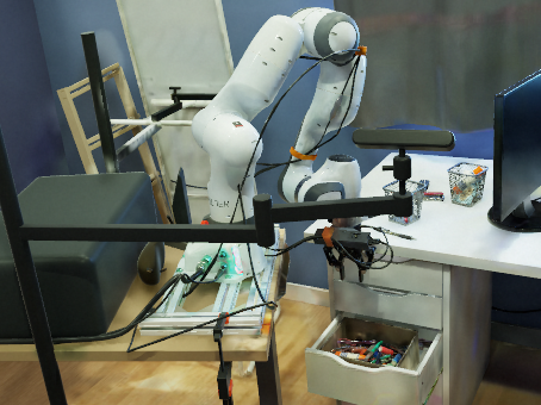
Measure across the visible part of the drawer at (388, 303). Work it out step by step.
Actual size ≈ 32.6 cm
Opposite edges: (333, 295), (443, 312)
Size in pixels = √((443 - 333)² + (312 - 295)²) = 111 px
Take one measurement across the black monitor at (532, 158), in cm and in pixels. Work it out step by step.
Actual size ≈ 44.0 cm
Opposite edges: (527, 233), (538, 70)
Size in pixels = √((538 - 527)² + (233 - 70)²) = 163 px
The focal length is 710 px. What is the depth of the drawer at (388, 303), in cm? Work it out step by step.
Distance = focal length × actual size / size in pixels = 710 × 32.6 / 111 = 208.5 cm
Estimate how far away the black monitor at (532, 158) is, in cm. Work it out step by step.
Distance = focal length × actual size / size in pixels = 710 × 44.0 / 163 = 191.7 cm
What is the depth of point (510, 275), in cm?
264.0
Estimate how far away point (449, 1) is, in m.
2.257
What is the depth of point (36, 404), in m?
2.698
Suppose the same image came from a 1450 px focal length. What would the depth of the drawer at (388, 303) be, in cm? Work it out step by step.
Distance = focal length × actual size / size in pixels = 1450 × 32.6 / 111 = 425.9 cm
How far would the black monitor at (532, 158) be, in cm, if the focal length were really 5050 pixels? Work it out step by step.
Distance = focal length × actual size / size in pixels = 5050 × 44.0 / 163 = 1363.2 cm
